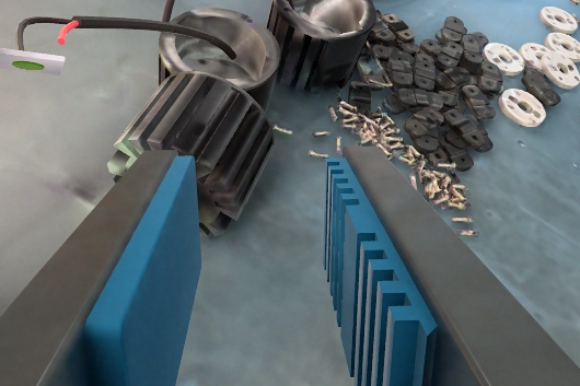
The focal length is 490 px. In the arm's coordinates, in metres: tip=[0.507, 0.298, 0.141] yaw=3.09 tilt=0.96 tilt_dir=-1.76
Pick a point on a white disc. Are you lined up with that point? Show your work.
White disc: at (519, 96)
Spot straight below the gripper: (210, 359)
Offset right in the image ≈ 0.165 m
Offset up in the image ≈ 0.144 m
Image right, in the arm's axes = (cos(yaw), sin(yaw)) = (cos(3.09), sin(3.09)) = (-0.999, 0.052)
Image up, in the arm's axes = (-sin(yaw), cos(yaw)) = (-0.052, -0.999)
Move = offset right · image right + offset up · image up = 0.165 · (-0.999, 0.052) + 0.144 · (-0.052, -0.999) = (-0.172, -0.135) m
New position = tip + move = (0.507, 0.298) + (-0.172, -0.135) = (0.335, 0.163) m
Length of the move = √((-0.172)² + (-0.135)²) = 0.219 m
Lined up (within 0.02 m)? 0.219 ≥ 0.02, so no
